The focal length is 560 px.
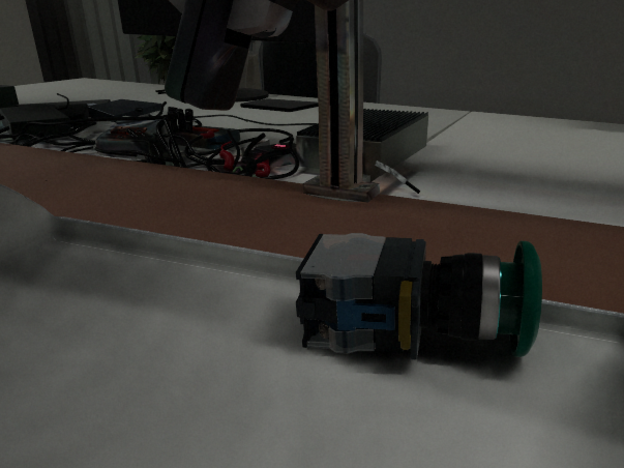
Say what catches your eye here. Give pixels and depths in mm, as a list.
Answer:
- green push button switch (338, 313): 179 mm

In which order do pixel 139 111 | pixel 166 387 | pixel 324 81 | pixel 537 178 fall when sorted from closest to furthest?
pixel 166 387 → pixel 324 81 → pixel 537 178 → pixel 139 111

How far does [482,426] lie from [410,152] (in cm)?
75.1

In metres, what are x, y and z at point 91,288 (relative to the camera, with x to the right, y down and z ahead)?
(-0.084, 0.022, 0.228)

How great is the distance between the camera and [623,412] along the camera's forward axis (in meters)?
0.155

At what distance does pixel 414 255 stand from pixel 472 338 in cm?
3.4

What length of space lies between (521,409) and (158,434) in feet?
0.341

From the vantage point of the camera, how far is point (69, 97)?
1419mm

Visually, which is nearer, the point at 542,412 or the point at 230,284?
the point at 542,412

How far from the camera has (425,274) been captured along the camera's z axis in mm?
180

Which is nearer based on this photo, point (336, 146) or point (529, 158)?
point (336, 146)

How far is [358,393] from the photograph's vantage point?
6.54 inches

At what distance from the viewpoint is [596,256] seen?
474mm

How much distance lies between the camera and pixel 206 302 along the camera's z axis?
21.8 centimetres

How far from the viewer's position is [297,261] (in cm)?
23.0

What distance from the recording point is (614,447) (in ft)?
0.465

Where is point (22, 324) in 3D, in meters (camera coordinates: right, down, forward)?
(-0.098, 0.032, 0.204)

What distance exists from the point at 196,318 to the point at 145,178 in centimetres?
55.1
